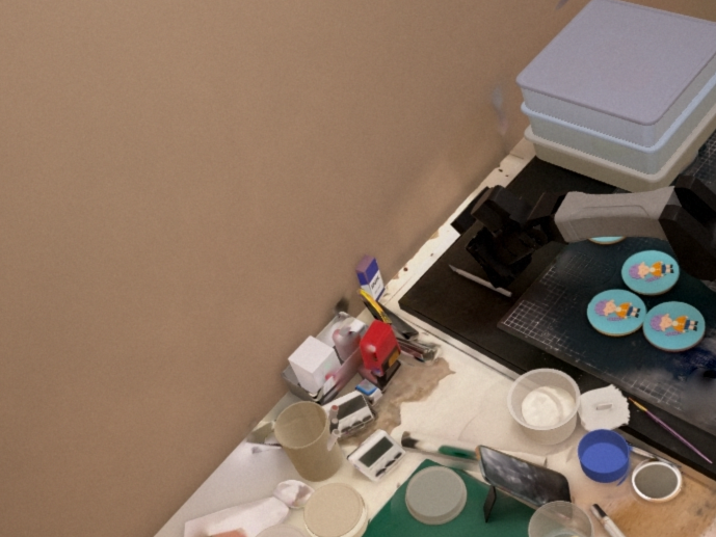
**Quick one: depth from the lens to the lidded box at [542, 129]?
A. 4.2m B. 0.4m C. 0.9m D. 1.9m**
D

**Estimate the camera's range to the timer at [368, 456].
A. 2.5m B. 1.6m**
B

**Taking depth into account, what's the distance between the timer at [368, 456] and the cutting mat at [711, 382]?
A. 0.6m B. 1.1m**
A

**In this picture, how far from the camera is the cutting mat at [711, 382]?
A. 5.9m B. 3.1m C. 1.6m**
C

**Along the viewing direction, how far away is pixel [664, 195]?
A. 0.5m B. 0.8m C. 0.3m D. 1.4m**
D

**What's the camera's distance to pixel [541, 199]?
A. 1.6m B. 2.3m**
A

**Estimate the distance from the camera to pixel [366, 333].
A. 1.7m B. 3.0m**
A

